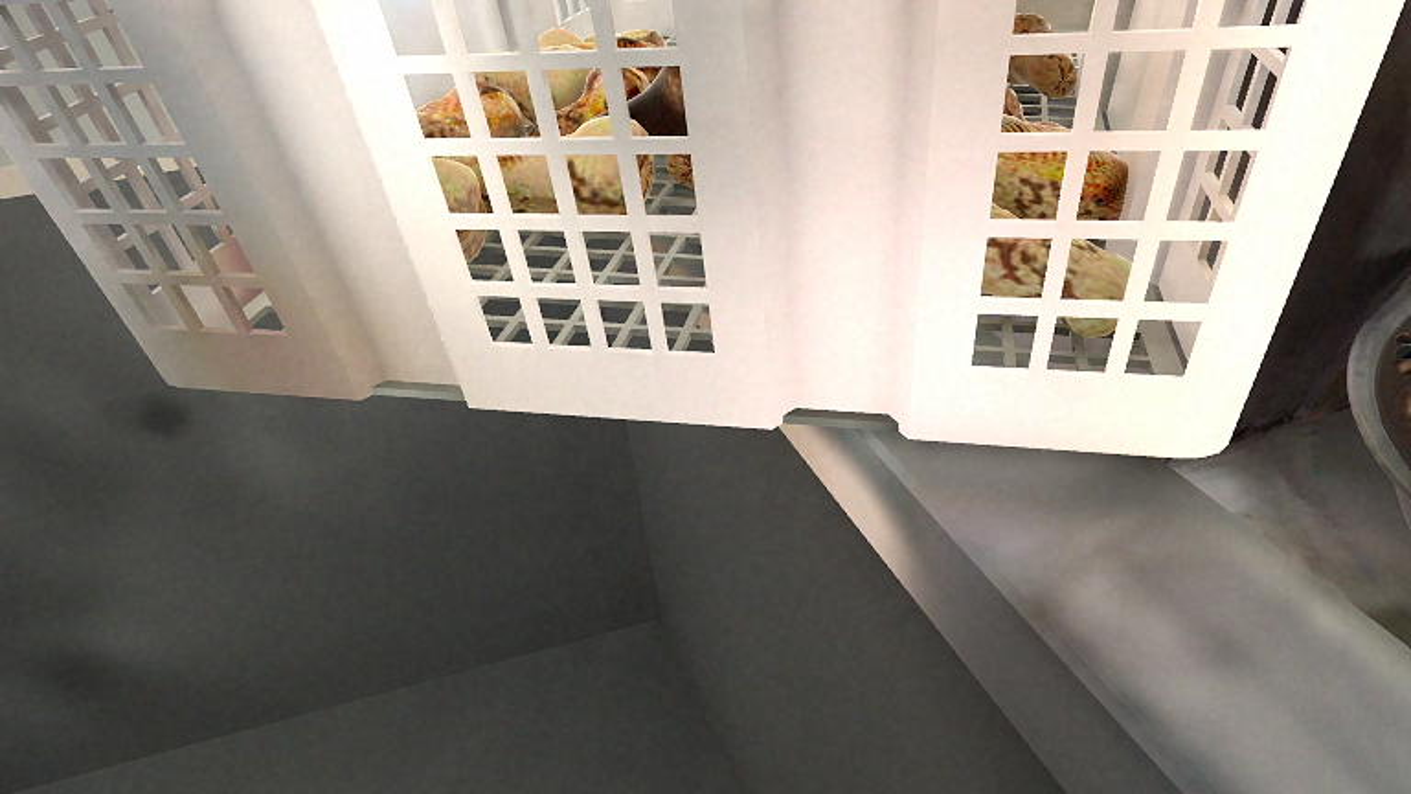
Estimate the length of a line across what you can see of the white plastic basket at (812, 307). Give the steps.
True span ~ 30.2 cm
Edge pixels: (58, 228), (1315, 228)
Span in the image = 1315 - 58 = 1257 px
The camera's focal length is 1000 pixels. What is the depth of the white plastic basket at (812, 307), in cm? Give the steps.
Depth = focal length * true span / span in the image = 1000 * 30.2 / 1257 = 24.0 cm
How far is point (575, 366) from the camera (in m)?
0.245
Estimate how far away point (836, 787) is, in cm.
37.0
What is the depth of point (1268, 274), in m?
0.191
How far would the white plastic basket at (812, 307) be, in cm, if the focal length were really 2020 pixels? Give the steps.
Depth = focal length * true span / span in the image = 2020 * 30.2 / 1257 = 48.5 cm
